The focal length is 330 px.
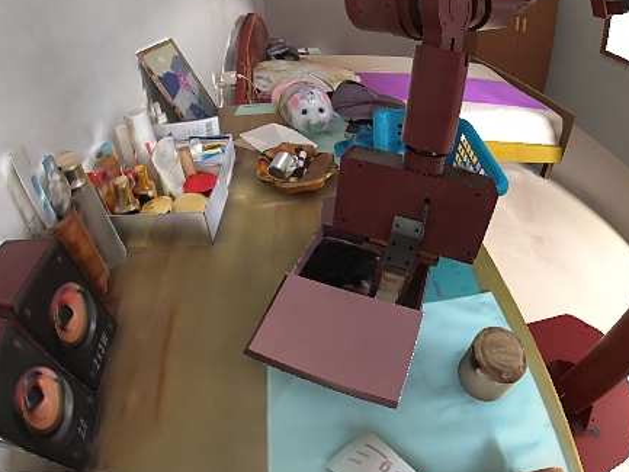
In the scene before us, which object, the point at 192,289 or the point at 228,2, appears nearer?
the point at 192,289

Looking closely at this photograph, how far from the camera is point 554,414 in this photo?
0.840ft

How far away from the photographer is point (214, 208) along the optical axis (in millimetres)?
474

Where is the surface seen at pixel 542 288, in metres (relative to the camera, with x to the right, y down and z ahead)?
(1.066, 0.263, 1.279)

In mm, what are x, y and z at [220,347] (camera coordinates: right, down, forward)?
(-103, 126, 343)

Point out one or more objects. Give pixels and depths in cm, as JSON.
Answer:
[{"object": "pink cardboard box", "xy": [310, 312], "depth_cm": 31.3}]

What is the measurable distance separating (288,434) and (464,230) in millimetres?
246

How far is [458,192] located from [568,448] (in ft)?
0.992

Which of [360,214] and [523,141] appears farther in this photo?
[523,141]

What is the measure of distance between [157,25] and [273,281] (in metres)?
0.724

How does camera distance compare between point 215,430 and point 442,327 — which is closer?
point 215,430

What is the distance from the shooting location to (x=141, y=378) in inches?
12.04

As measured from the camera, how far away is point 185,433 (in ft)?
0.872

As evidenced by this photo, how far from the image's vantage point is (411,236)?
291mm

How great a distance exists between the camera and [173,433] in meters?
0.264

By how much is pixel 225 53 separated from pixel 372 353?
1595 mm

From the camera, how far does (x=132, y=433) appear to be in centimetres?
25.7

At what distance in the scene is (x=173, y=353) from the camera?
33.3 cm
